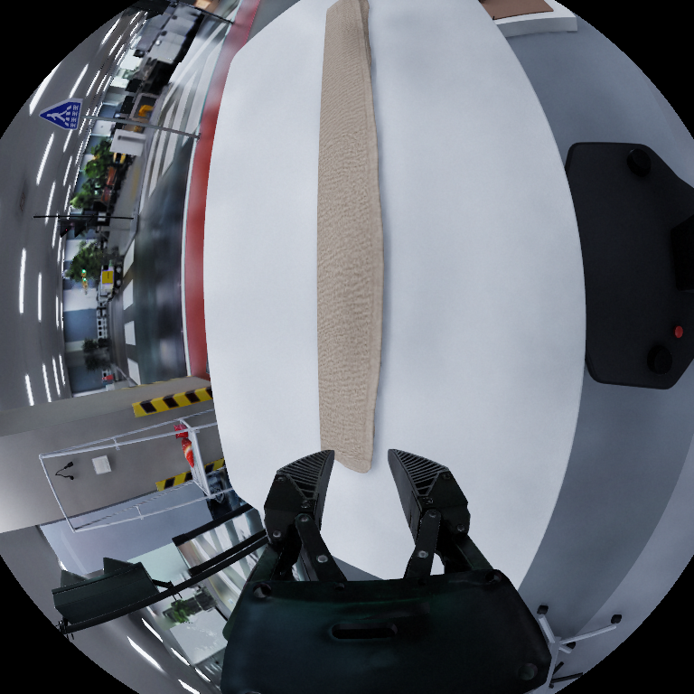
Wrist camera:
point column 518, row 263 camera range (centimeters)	19.3
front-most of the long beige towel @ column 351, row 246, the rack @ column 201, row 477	long beige towel
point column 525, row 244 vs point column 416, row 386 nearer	point column 525, row 244
